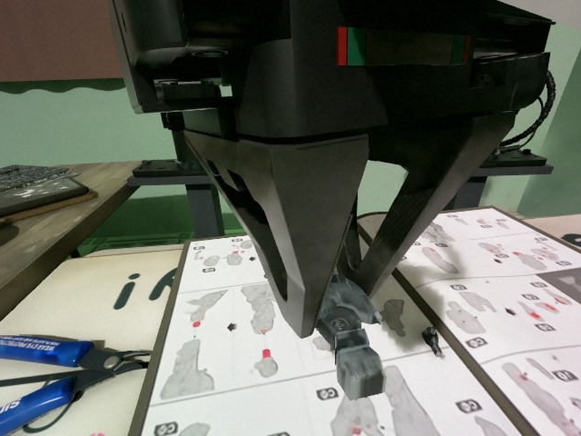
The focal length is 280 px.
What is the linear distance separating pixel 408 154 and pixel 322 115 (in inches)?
1.89

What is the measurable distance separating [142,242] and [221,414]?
2.618 feet

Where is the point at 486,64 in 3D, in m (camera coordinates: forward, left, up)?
(0.384, -0.270, 0.211)

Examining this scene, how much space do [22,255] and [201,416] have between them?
270mm

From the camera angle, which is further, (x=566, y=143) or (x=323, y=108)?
(x=566, y=143)

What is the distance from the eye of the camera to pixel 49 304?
8.25 inches

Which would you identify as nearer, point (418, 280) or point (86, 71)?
point (418, 280)

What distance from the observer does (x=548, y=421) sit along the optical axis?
126mm

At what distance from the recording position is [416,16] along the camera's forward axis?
0.153ft

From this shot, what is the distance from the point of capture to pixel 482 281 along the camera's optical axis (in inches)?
8.33

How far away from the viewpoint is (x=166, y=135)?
2.404 ft

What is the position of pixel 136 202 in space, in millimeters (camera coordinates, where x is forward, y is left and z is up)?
(810, 458, 48)

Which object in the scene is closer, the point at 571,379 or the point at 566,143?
the point at 571,379

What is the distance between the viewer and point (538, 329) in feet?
0.563

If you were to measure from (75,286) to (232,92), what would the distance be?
0.257 meters

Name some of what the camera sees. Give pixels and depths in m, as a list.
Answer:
- blue side nippers (34, 402): 0.135 m
- gray leg assembly (345, 336): 0.091 m
- phone case (24, 199): 0.355 m

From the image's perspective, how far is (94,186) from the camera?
0.446 meters

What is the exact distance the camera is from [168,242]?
82.2 cm
